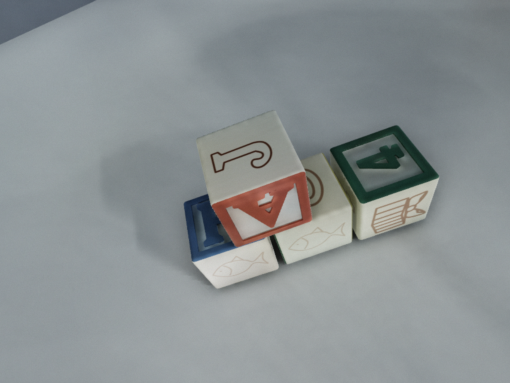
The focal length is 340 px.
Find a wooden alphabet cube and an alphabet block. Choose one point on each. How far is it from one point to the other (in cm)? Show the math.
Wooden alphabet cube: at (397, 191), depth ≈ 12.1 cm
Alphabet block: at (236, 174), depth ≈ 10.4 cm
Offset across the image ≈ 5.8 cm
Depth offset = 12.1 − 10.4 = 1.7 cm
Distance = √(offset across the image² + depth offset²) = √(5.8² + 1.7²) = 6.0 cm
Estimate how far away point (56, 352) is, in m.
0.152
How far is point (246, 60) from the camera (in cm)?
24.4
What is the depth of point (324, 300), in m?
0.135
